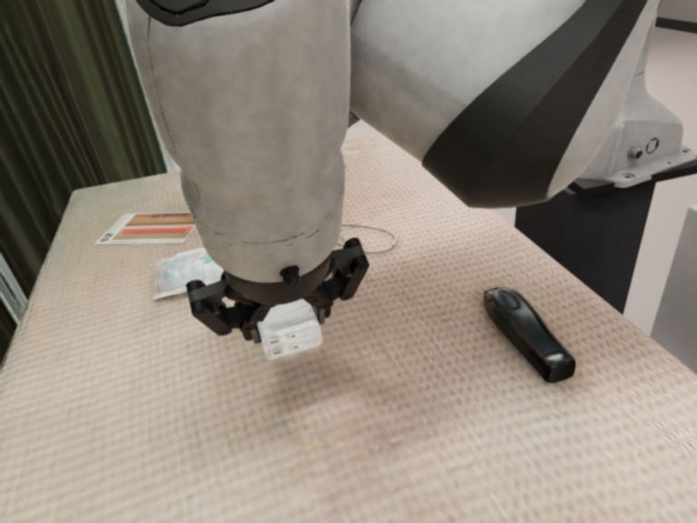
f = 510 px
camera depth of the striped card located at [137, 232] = 29.7 in
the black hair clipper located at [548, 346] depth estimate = 17.7 in
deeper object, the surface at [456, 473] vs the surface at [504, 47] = the surface at [456, 473]
